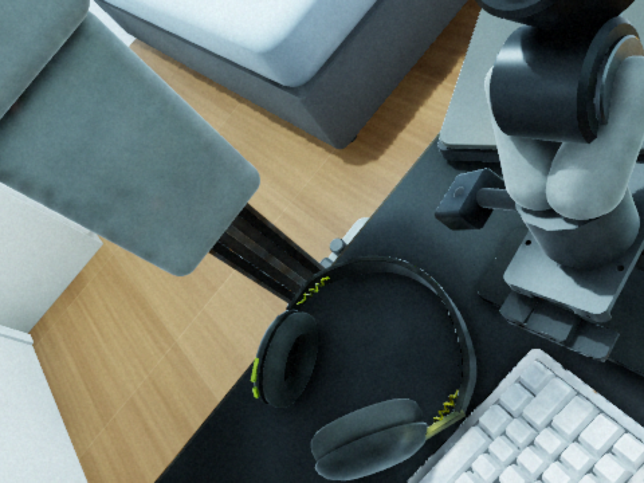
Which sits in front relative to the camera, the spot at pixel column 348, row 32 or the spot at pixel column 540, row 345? spot at pixel column 540, row 345
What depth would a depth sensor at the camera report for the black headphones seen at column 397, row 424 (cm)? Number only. 38.4
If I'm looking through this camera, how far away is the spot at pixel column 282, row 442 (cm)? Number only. 48.7
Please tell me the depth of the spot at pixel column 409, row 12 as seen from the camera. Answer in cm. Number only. 145.7
